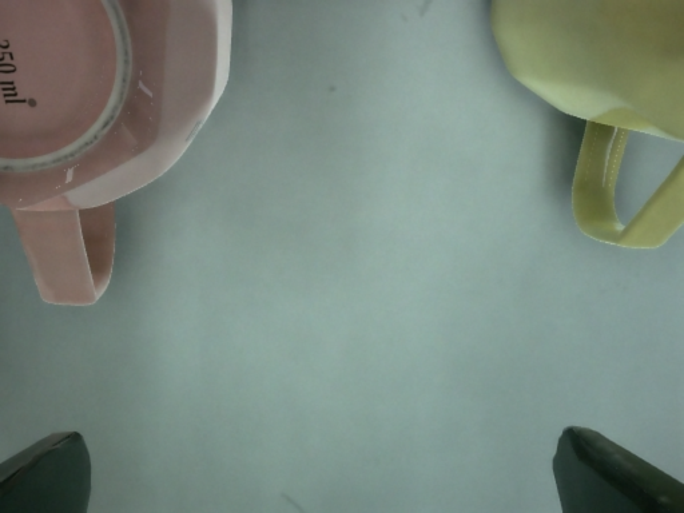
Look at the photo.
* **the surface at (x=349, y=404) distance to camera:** 0.313 m.
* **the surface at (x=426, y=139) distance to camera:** 0.285 m.
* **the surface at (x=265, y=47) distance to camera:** 0.269 m.
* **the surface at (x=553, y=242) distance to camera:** 0.302 m.
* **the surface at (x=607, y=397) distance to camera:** 0.325 m.
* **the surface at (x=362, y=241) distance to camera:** 0.293 m.
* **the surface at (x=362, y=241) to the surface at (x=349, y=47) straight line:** 0.068 m.
